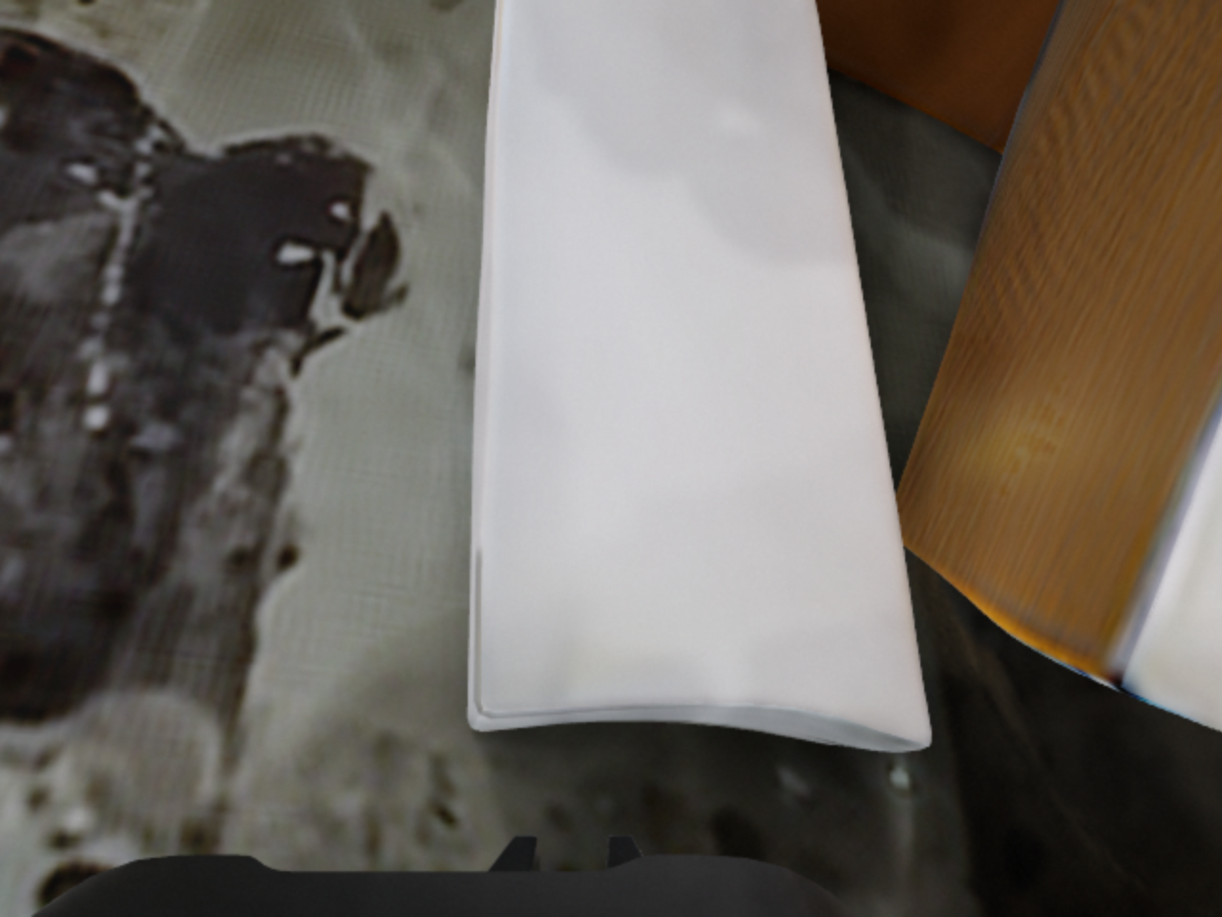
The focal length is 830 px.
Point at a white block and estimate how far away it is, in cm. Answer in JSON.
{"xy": [680, 530], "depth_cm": 16.8}
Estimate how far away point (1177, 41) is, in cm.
15.4
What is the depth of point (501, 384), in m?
0.171
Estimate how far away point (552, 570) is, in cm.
15.8
